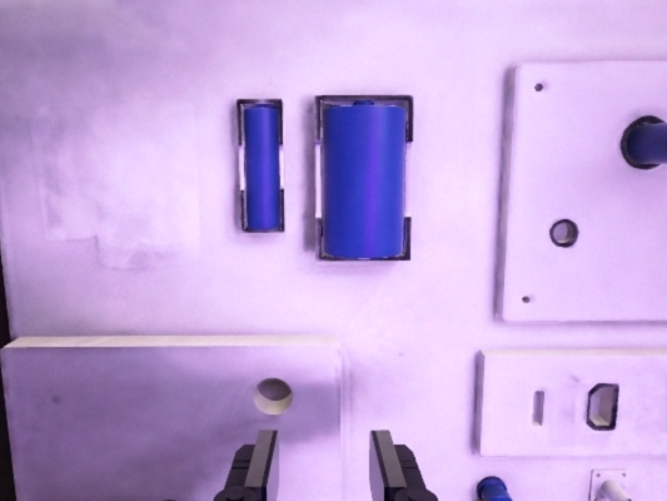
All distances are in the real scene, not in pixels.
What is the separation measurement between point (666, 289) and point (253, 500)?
197mm

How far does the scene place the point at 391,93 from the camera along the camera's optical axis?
22.5 cm

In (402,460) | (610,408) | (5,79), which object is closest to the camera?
(402,460)

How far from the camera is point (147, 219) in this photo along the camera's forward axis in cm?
23.2

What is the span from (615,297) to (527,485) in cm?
10.1

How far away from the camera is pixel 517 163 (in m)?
0.223

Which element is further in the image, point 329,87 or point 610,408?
point 610,408

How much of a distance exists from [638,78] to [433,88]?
0.083 metres

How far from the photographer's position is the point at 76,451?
0.773 ft

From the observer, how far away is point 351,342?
24.4 centimetres

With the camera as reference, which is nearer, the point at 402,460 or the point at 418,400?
the point at 402,460

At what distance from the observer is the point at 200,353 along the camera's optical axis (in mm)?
229

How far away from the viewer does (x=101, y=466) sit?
23.7 centimetres

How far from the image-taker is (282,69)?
0.223 metres

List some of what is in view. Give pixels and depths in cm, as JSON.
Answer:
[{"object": "thin blue rod", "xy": [259, 147], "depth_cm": 21.4}, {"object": "thick blue cylinder", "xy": [367, 183], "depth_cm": 19.8}]

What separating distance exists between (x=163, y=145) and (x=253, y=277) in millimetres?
70

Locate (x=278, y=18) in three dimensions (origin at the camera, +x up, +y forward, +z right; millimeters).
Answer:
(97, 219, -23)

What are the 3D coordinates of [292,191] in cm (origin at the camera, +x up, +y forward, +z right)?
(2.6, 23.1, -1.8)
